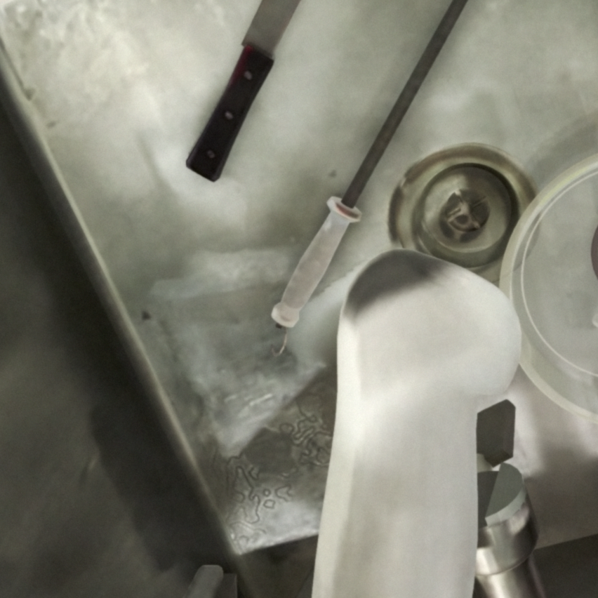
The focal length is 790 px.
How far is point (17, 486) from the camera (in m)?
0.53
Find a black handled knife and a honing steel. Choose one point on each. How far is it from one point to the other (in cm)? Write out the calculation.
Black handled knife: at (257, 55), depth ≈ 61.5 cm
Honing steel: at (312, 260), depth ≈ 65.9 cm
Difference across the image ≈ 16.1 cm
Depth difference = 65.9 - 61.5 = 4.4 cm
Total distance = √(difference across the image² + depth difference²) = √(16.1² + 4.4²) = 16.7 cm
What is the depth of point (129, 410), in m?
0.69
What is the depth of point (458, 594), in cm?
15.1
